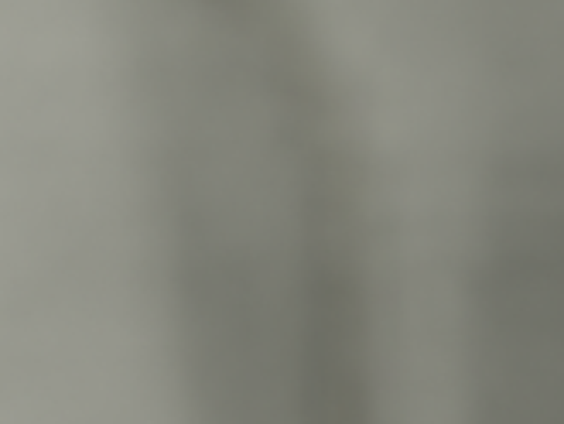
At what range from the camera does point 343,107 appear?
0.488 feet

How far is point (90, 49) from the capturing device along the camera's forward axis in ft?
0.487

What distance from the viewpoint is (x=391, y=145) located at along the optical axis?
0.149 metres

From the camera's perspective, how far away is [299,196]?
0.152 metres

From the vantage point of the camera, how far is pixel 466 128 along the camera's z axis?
14.9 centimetres

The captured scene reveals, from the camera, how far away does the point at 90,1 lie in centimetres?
14.8

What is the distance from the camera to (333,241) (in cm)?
15.2

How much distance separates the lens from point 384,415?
15.4 centimetres

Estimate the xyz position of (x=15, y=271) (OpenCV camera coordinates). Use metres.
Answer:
(-0.020, 0.004, 0.152)

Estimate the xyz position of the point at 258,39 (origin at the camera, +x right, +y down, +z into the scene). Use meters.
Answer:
(-0.002, -0.012, 0.148)

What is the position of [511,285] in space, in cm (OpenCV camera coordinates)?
(1.7, 0.5, 15.2)

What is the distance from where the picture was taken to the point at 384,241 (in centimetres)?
15.1
